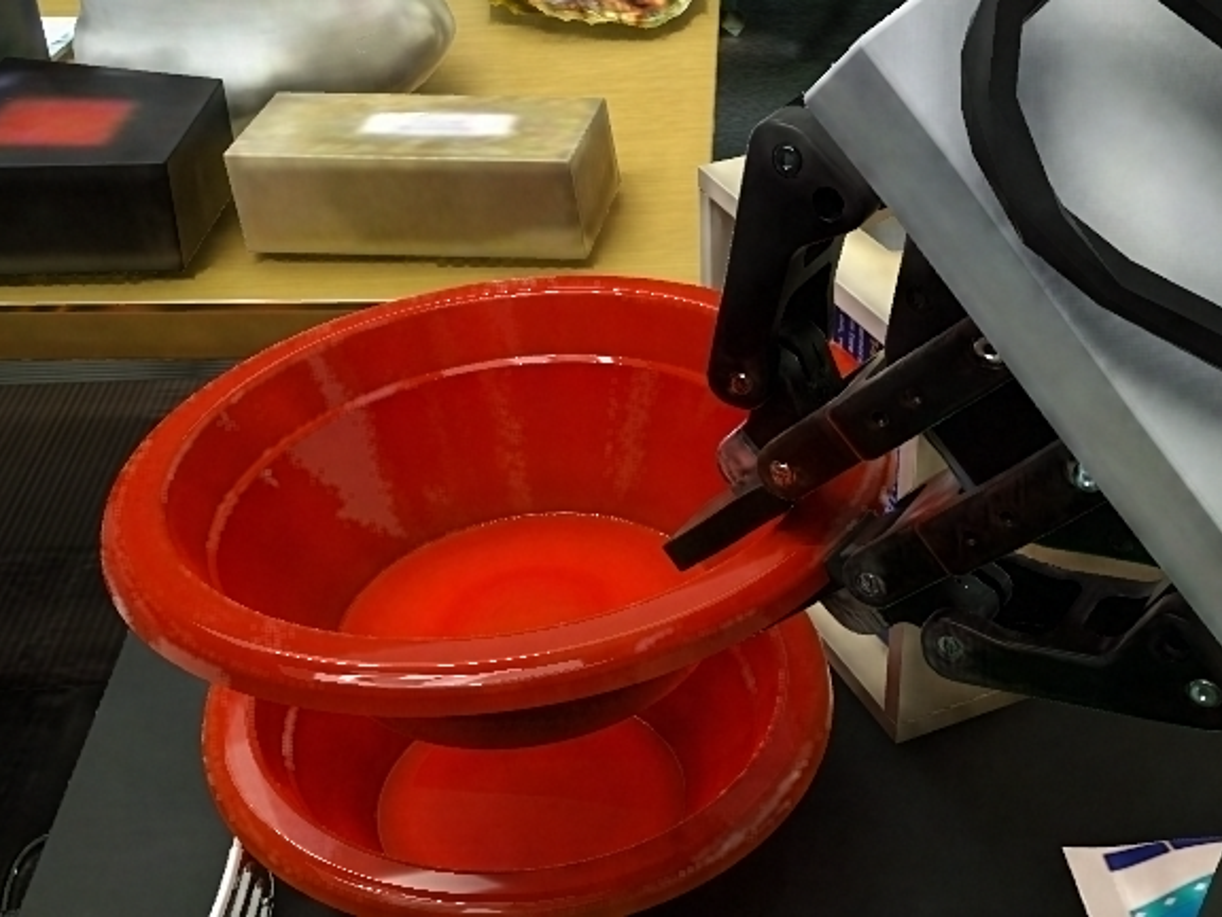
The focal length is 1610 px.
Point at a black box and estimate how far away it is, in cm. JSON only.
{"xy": [20, 134], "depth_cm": 72.9}
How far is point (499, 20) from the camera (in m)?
1.012
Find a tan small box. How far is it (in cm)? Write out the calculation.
Pixel: (512, 170)
Edge pixels: (227, 172), (621, 178)
Size in the image = √((621 − 227)² + (178 − 172)²) = 394 px
True size ≈ 18.1 cm
Distance = focal length × true size / size in the image = 1610 × 18.1 / 394 = 74.0 cm
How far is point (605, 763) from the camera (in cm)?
49.2
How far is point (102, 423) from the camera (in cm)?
206.1
